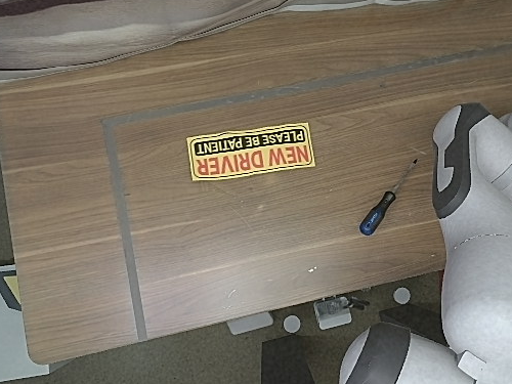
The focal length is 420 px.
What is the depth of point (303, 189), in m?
0.935
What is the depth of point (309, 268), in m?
0.916
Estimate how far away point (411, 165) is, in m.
0.959
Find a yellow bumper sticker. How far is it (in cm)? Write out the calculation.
Position in the image: (258, 144)
Edge pixels: (190, 160), (311, 143)
Apparent size = sqrt((311 - 190)^2 + (160 - 143)^2) = 122 px
Actual size: about 26.6 cm
Depth = focal length * actual size / apparent size = 420 * 26.6 / 122 = 91.6 cm
